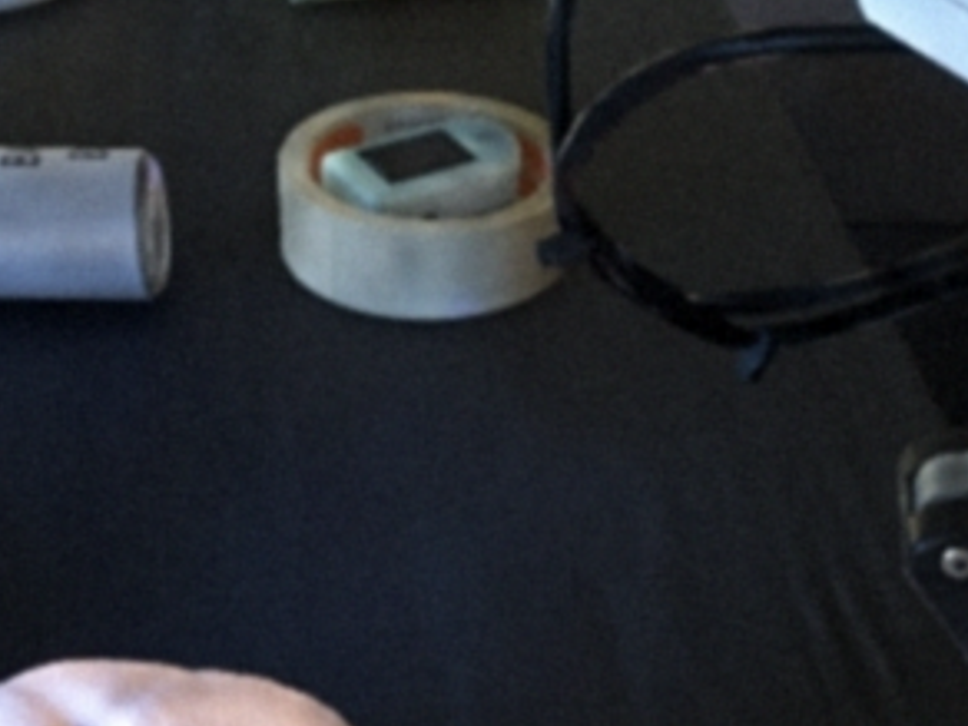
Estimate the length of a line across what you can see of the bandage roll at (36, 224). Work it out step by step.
Actual span ≈ 4.5 cm
Edges: (36, 149), (36, 298)
Apparent span = 298 - 149 = 149 px
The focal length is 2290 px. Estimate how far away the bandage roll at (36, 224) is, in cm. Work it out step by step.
Depth = focal length * actual span / apparent span = 2290 * 4.5 / 149 = 69.2 cm
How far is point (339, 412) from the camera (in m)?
0.66
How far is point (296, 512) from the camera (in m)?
0.62
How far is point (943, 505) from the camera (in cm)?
34.0
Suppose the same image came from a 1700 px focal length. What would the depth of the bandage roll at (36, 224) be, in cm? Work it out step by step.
Depth = focal length * actual span / apparent span = 1700 * 4.5 / 149 = 51.3 cm
